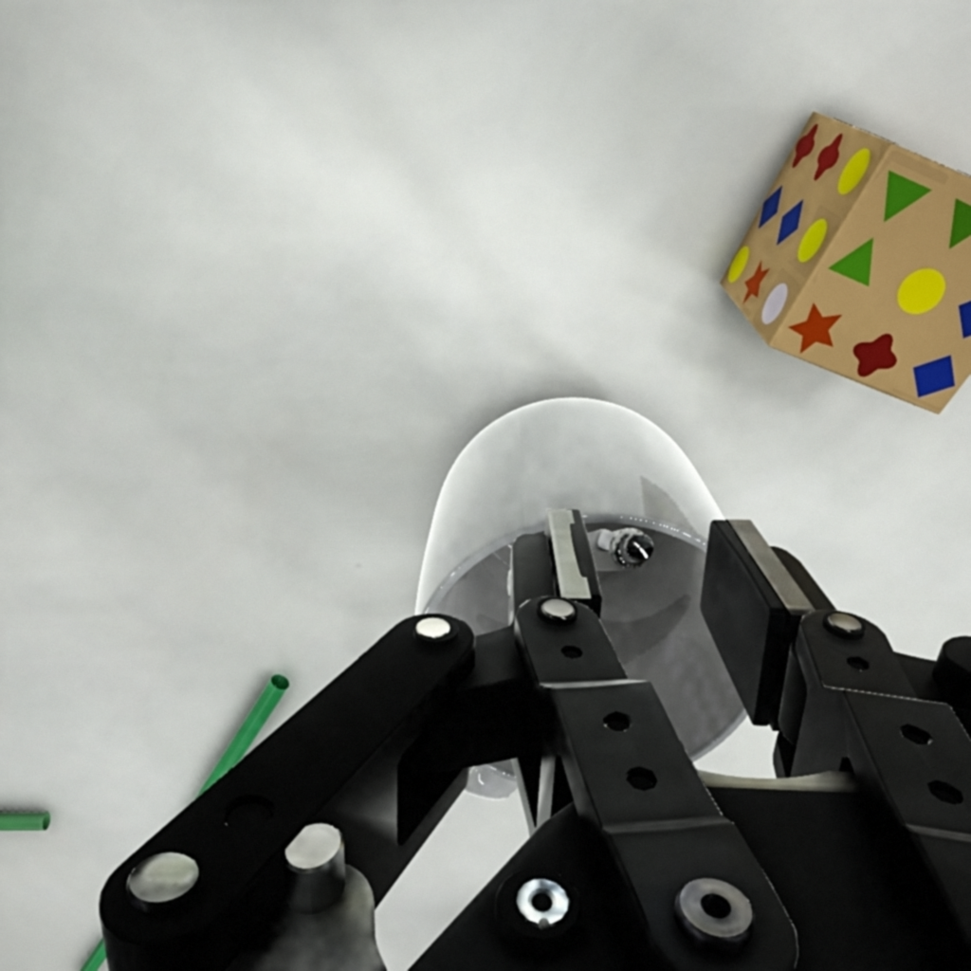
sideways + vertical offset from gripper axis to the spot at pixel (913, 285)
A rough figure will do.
Right by 7 centimetres, then up by 5 centimetres
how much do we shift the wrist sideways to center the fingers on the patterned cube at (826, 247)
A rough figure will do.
Right by 5 centimetres
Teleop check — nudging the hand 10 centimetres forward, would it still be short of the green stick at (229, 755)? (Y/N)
Y
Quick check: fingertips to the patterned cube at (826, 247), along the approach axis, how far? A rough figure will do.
About 6 centimetres
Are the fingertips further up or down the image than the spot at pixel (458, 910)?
Up
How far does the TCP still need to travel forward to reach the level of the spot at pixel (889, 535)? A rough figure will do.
About 13 centimetres
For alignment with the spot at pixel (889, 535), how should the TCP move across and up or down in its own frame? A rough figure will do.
Right by 12 centimetres, then down by 6 centimetres
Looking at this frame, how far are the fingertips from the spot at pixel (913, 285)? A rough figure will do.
About 11 centimetres
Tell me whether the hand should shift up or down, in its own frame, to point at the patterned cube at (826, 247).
Up
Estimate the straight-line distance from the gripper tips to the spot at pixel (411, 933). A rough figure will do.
About 35 centimetres
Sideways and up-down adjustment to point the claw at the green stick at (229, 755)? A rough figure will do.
Left by 14 centimetres, then down by 16 centimetres
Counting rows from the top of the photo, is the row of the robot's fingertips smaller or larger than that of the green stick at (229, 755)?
Smaller
